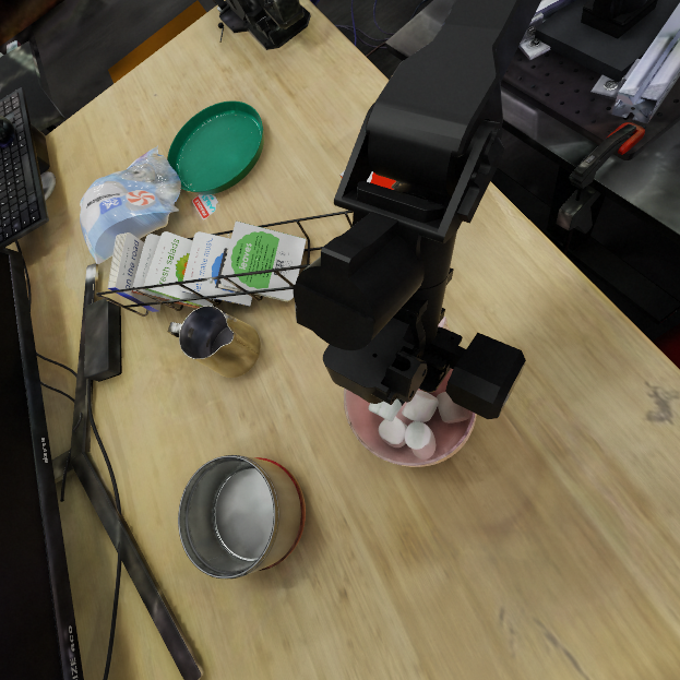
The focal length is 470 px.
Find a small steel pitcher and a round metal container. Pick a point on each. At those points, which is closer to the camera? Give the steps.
Small steel pitcher: pixel (236, 356), depth: about 58.6 cm
Round metal container: pixel (234, 524), depth: about 52.8 cm
Depths: 52.8 < 58.6
Closer: round metal container
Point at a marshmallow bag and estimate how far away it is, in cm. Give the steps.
Pixel: (148, 210)
Opposite edges: (82, 231), (177, 176)
Span in pixels = sqrt((177 - 82)^2 + (231 - 176)^2) = 110 px
Physical span: about 17.7 cm
Depth = focal length * physical span / span in pixels = 470 * 17.7 / 110 = 75.6 cm
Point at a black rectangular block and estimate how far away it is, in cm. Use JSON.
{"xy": [97, 343], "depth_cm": 70.3}
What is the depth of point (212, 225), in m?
0.747
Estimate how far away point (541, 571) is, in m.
0.432
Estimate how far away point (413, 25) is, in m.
0.812
